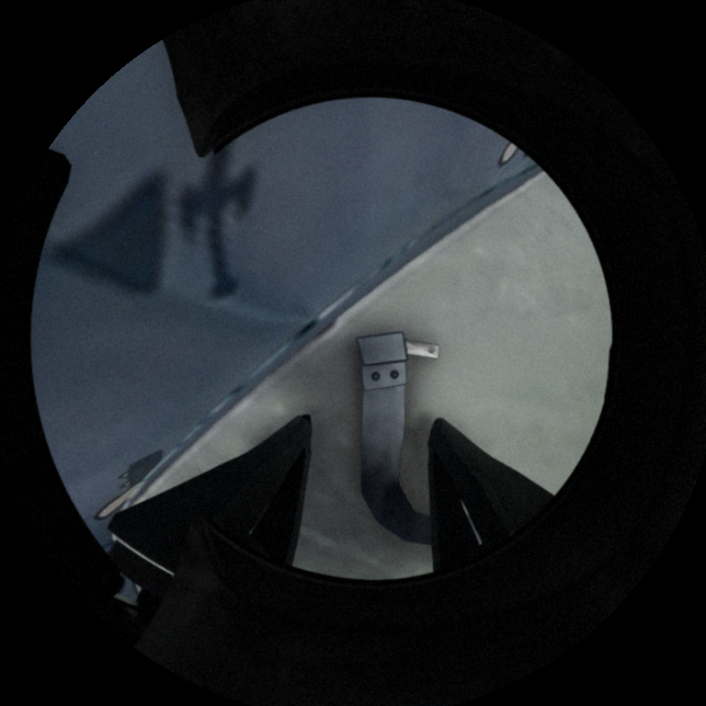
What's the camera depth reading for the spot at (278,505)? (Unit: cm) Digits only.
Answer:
7.8
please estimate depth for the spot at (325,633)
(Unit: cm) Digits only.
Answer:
1.1
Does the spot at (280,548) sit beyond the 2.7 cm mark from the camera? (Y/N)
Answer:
Y.
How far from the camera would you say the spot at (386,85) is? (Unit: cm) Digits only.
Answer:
0.9
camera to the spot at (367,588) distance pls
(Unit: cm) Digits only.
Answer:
1.1
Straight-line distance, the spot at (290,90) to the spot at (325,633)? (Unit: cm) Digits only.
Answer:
3.8
